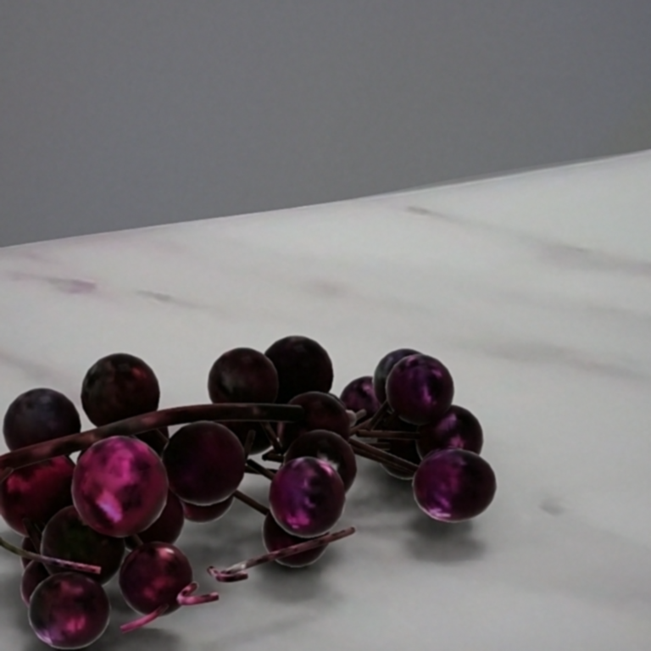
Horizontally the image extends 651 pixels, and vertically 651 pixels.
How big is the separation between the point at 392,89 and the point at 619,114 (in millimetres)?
201

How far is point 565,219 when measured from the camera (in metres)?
0.84

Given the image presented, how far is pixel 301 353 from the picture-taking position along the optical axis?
2.008 feet

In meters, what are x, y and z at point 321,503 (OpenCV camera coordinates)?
(-0.001, 0.039, 0.567)

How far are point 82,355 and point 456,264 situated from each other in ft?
0.46

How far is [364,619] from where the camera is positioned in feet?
1.85

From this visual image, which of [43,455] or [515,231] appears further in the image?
[515,231]

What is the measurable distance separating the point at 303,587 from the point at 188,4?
1.14 m

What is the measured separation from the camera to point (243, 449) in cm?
57.3

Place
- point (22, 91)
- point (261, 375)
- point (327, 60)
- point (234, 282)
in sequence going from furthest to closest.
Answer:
point (327, 60), point (22, 91), point (234, 282), point (261, 375)

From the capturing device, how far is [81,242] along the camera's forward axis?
80.8 cm

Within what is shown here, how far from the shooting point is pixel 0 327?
0.73 metres

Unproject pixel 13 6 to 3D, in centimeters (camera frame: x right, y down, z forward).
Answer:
(-19.6, -20.1, 162.5)

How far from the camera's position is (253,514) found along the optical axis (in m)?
0.62

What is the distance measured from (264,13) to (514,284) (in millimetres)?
962

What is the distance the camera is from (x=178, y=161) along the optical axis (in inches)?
67.71

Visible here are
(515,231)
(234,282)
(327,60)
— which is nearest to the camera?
(234,282)

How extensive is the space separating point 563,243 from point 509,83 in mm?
1027

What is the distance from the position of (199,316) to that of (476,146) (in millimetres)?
1108

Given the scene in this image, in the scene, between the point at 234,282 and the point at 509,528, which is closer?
the point at 509,528

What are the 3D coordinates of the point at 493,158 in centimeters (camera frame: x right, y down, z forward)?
(12.1, -12.0, 184.9)

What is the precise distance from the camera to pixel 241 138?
5.704ft

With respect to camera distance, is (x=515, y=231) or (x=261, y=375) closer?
(x=261, y=375)
